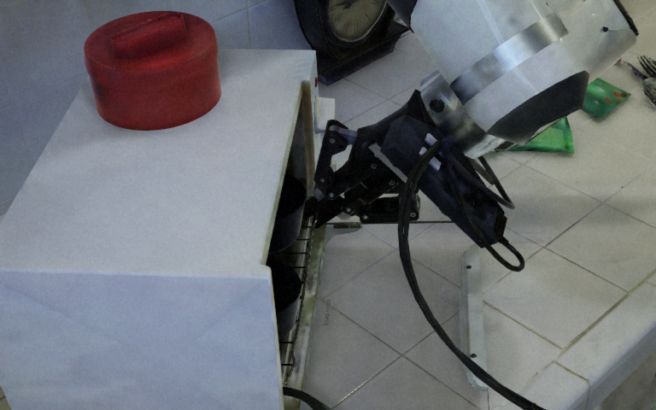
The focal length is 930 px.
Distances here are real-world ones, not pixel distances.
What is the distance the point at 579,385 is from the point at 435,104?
287 mm

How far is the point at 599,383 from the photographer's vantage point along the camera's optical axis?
33.89 inches

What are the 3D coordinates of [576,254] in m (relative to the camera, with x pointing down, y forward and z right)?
(0.052, 0.989, 0.263)

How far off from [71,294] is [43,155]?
166 mm

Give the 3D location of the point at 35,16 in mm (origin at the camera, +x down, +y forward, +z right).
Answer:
(-204, 1009, -316)

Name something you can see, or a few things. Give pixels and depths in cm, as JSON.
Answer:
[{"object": "red round container", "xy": [181, 55], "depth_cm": 82.4}, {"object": "oven rack", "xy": [287, 380], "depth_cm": 75.6}]

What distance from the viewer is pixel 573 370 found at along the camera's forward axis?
0.858 m

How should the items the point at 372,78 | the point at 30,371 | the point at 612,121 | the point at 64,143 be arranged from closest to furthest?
the point at 30,371 < the point at 64,143 < the point at 612,121 < the point at 372,78

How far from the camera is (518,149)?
1144 millimetres

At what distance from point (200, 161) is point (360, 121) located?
454 mm

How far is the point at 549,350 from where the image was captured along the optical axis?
87.9 centimetres

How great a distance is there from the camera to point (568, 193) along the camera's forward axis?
1.075 meters

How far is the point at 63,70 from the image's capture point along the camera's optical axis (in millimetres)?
1063

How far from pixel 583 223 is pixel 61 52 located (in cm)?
61.3

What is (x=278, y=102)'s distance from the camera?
2.845ft

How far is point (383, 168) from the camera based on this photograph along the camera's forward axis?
0.877 meters

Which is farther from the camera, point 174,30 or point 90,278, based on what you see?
point 174,30

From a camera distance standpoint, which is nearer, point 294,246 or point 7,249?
point 7,249
